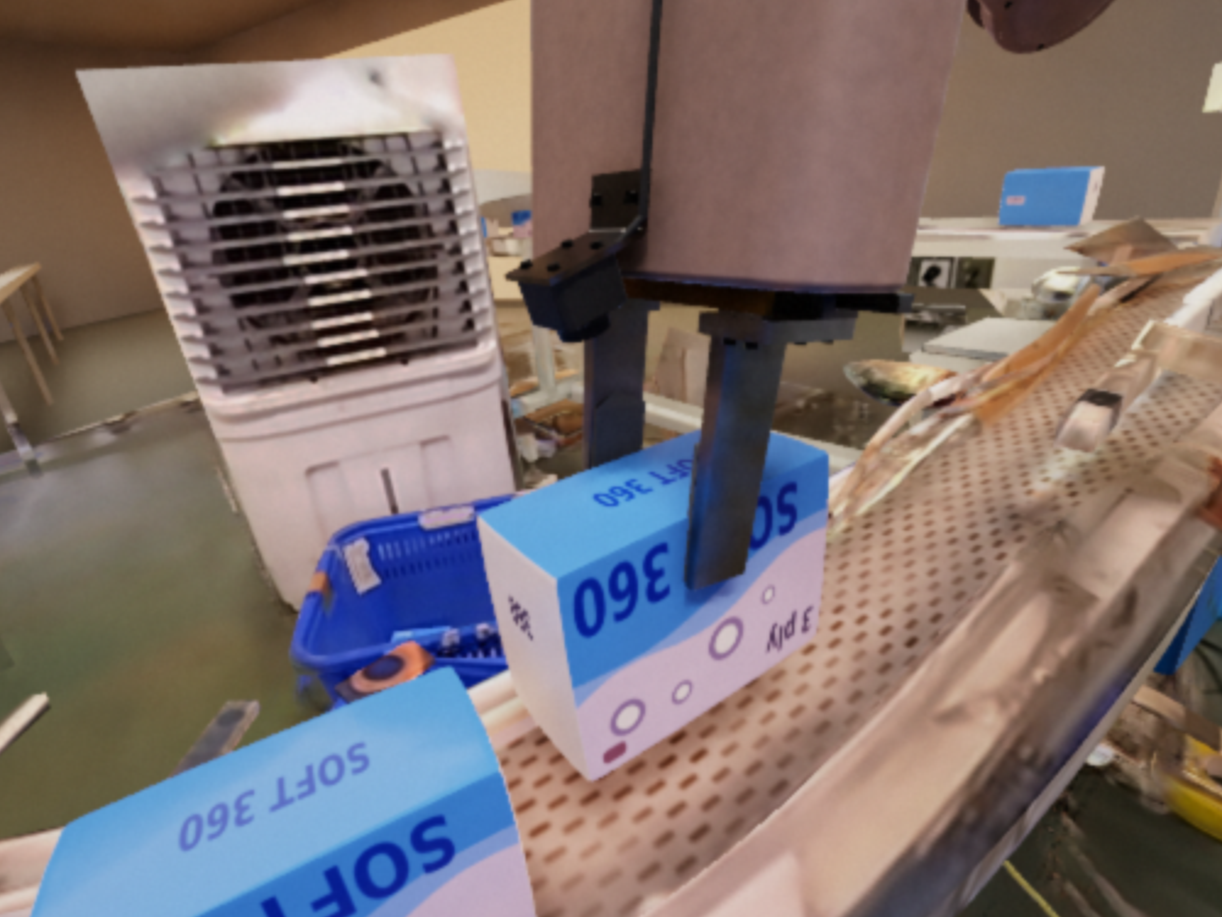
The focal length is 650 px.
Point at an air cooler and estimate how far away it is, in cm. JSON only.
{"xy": [336, 350], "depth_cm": 144.8}
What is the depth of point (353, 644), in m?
1.357
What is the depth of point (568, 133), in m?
0.219
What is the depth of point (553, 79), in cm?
22.2
